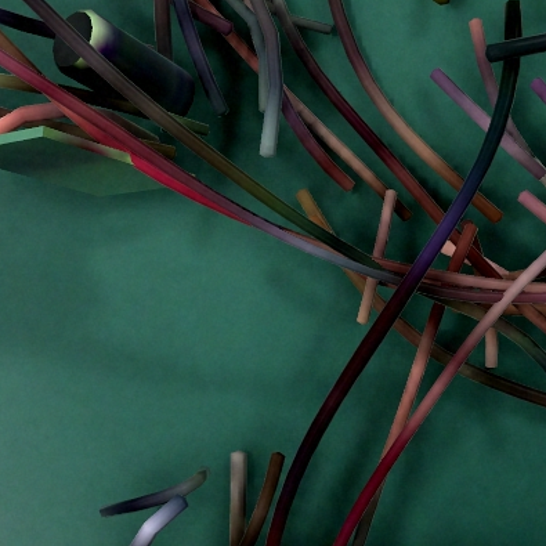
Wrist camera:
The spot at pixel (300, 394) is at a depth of 125 millimeters.
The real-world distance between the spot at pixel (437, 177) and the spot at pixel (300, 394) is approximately 31 millimeters.
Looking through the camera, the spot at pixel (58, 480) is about 125 millimeters away.
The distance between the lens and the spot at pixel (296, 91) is 124 millimeters.
